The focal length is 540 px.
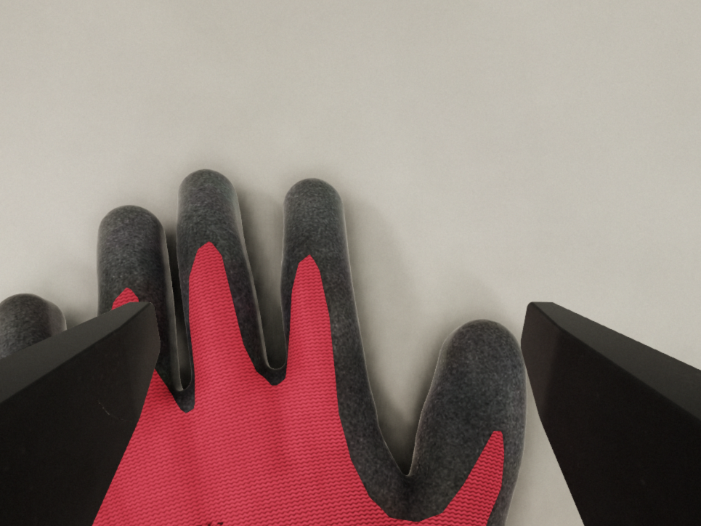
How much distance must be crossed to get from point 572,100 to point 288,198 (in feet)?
0.405

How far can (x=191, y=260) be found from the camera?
160 mm

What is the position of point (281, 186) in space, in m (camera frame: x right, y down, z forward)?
(-0.026, -0.029, 0.207)

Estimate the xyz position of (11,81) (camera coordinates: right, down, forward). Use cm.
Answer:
(-13.6, -7.3, 21.8)

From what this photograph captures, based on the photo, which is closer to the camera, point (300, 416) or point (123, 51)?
point (300, 416)

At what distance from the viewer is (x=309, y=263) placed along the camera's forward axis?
0.162m

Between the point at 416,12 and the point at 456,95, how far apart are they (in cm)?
4.2

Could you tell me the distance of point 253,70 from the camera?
0.222 metres

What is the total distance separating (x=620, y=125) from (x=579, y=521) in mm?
149

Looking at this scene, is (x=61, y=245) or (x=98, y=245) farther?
(x=61, y=245)

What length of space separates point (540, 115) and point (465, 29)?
0.049 metres

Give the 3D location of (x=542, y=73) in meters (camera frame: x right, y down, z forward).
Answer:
(0.078, -0.077, 0.224)

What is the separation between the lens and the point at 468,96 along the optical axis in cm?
22.0

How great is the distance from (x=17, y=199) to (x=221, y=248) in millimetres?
98

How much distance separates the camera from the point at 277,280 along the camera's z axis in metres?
0.196

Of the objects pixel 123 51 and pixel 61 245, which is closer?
pixel 61 245

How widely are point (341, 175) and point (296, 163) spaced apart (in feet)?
0.058

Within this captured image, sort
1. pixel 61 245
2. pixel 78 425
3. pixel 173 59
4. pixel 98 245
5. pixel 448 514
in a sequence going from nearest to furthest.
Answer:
pixel 78 425
pixel 448 514
pixel 98 245
pixel 61 245
pixel 173 59

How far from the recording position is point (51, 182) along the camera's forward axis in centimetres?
20.6

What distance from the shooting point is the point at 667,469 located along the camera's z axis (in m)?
0.062

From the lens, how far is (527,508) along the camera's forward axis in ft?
0.577

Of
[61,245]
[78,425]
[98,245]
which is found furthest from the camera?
[61,245]

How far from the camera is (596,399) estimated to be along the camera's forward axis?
76 millimetres
